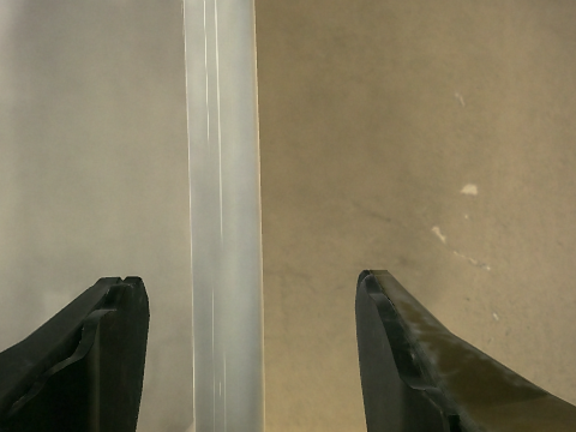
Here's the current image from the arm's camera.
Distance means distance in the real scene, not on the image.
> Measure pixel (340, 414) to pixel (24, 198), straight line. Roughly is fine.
15 cm
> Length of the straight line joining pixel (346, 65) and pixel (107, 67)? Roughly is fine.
10 cm
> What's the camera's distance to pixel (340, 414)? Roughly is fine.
34 cm
